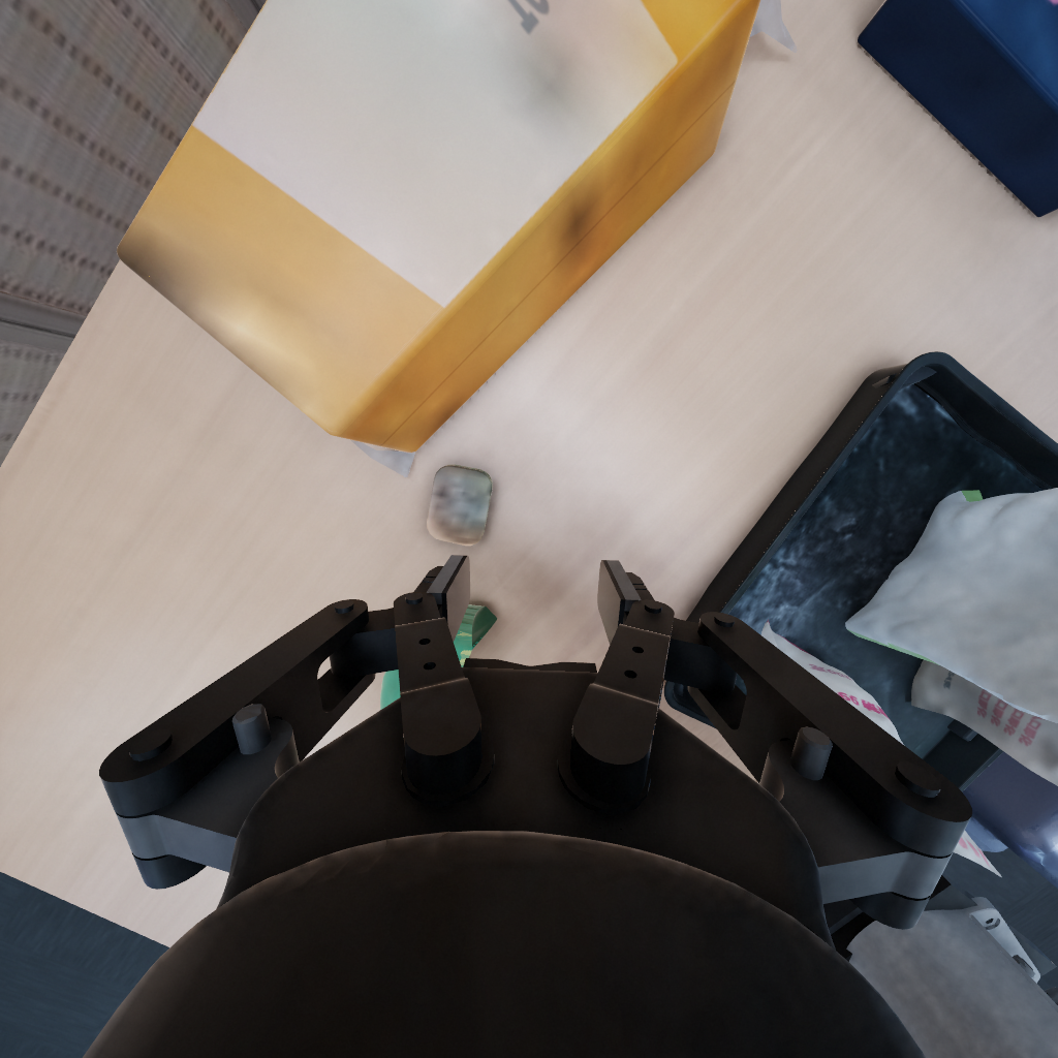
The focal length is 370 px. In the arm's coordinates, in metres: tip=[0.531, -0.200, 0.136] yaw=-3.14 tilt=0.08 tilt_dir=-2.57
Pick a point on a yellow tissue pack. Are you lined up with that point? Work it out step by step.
Yellow tissue pack: at (414, 168)
Going straight down, the gripper lands at: (525, 518)
Gap right in the image ~ -0.053 m
Gap up in the image ~ 0.165 m
Image right, in the arm's axes = (cos(yaw), sin(yaw)) = (cos(-3.14), sin(-3.14)) = (-1.000, -0.002)
Image up, in the arm's axes = (-sin(yaw), cos(yaw)) = (0.002, -1.000)
Move = gap right * image right + gap up * image up = -0.053 * (-1.000, -0.002) + 0.165 * (0.002, -1.000) = (0.053, -0.165) m
New position = tip + move = (0.531, -0.200) + (0.053, -0.165) = (0.584, -0.365) m
Distance to move = sqrt(0.053**2 + (-0.165)**2) = 0.173 m
Lined up (within 0.02 m)? 0.173 >= 0.02, so no
